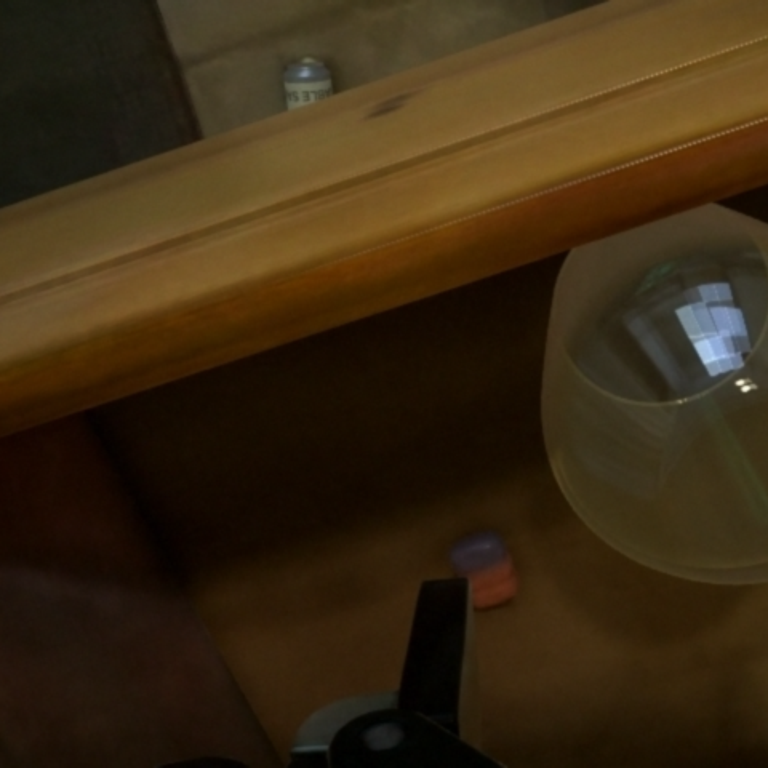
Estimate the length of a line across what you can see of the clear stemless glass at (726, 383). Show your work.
Real size ≈ 8.6 cm
Endpoints: (698, 580), (750, 216)
Apparent size = √((750 − 698)² + (580 − 216)²) = 368 px
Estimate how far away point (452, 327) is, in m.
0.322
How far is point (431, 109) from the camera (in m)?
0.223
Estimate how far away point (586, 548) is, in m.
0.362
